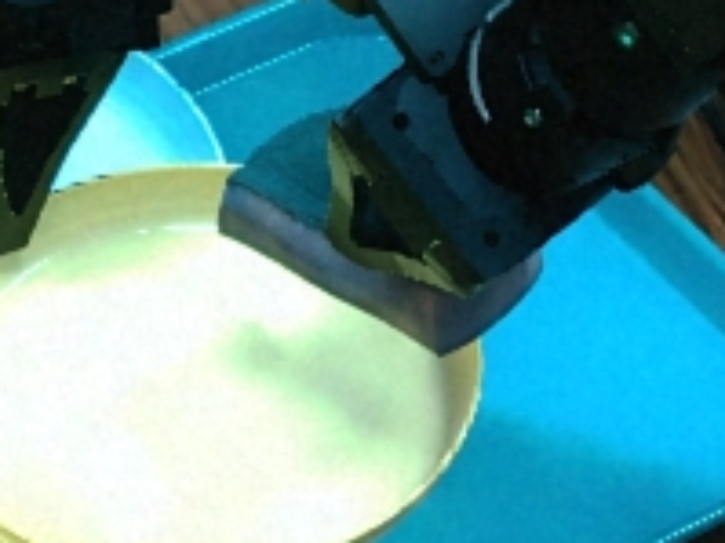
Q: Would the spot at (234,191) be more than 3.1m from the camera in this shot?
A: No
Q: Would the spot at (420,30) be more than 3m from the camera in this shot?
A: No
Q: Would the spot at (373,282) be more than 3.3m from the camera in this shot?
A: No
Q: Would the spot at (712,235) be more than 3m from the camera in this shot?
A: No
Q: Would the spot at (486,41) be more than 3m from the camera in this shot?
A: No
